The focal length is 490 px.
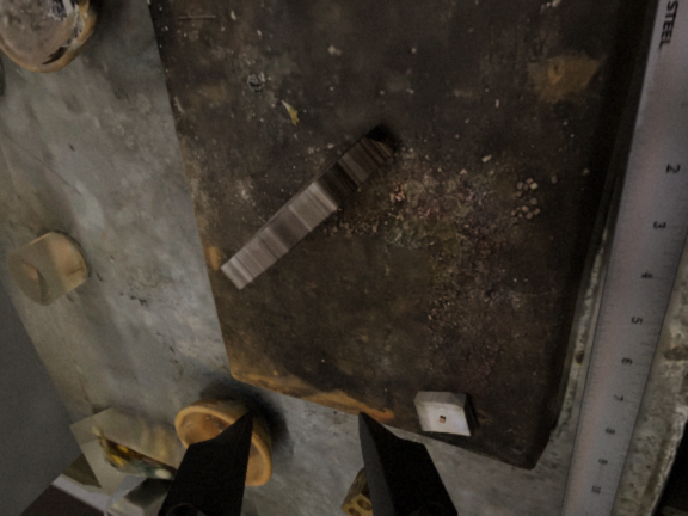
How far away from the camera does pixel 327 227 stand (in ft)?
0.854

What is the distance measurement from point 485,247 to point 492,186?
0.099ft

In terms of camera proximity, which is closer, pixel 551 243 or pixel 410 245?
pixel 551 243

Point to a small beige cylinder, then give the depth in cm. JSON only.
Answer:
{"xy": [48, 255], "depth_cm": 39.1}

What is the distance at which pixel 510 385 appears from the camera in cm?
26.4

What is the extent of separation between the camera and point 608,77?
7.07 inches

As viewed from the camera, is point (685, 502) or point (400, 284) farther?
point (685, 502)

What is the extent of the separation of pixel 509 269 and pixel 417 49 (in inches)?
4.11

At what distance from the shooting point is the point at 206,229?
298 millimetres

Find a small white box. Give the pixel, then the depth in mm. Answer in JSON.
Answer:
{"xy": [436, 404], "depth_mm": 282}

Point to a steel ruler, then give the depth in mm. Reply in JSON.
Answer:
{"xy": [618, 367], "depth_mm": 264}

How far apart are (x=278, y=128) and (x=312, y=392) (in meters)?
0.182

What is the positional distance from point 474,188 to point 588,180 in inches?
1.67

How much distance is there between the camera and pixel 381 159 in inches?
8.28

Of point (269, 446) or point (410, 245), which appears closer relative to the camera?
point (410, 245)

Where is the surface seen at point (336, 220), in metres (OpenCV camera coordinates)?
(-0.004, -0.019, 0.256)

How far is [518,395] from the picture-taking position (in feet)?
0.871

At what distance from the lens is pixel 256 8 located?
0.711ft

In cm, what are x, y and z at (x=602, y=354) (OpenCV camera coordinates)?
(13.1, 4.9, 26.3)

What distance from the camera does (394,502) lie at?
100mm
